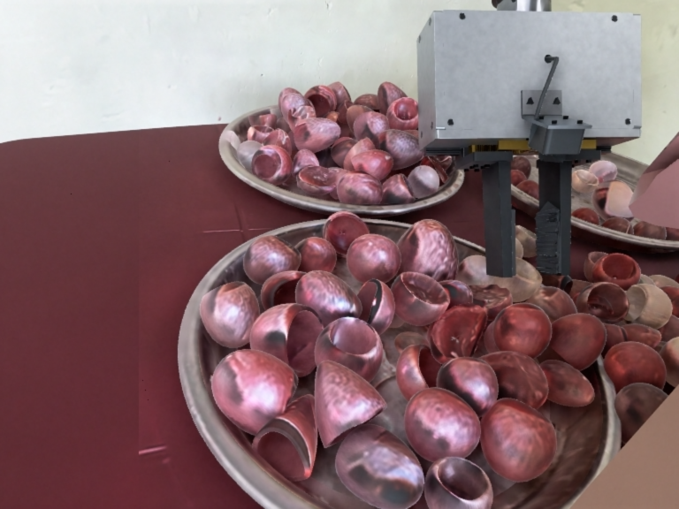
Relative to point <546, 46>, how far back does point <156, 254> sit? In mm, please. 52
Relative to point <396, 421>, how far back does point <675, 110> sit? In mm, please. 1328
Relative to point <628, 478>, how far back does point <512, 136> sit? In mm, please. 193
